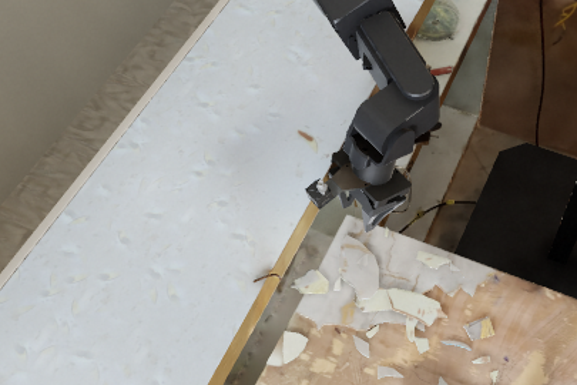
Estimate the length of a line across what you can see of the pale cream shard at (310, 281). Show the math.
True span ≈ 5.5 cm
Endpoints: (293, 281), (329, 281)
Apparent span = 329 - 293 = 36 px
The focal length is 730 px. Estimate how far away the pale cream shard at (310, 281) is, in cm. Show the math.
Distance = focal length · true span / apparent span = 730 · 5.5 / 36 = 111.5 cm
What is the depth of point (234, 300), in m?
0.947
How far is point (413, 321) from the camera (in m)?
1.087
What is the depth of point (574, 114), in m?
2.277
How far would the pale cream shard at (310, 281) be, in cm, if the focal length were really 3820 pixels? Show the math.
Distance = focal length · true span / apparent span = 3820 · 5.5 / 36 = 583.6 cm
